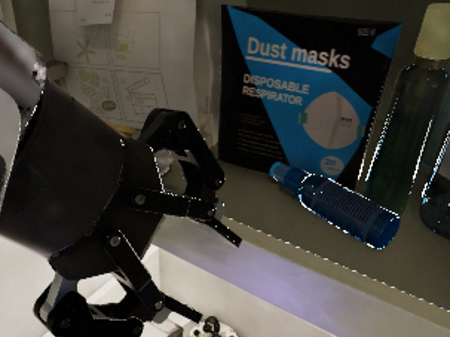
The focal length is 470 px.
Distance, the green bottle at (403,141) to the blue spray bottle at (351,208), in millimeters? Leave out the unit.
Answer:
66
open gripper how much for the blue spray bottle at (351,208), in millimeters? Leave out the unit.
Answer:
32
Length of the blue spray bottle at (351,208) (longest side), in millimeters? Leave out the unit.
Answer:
87
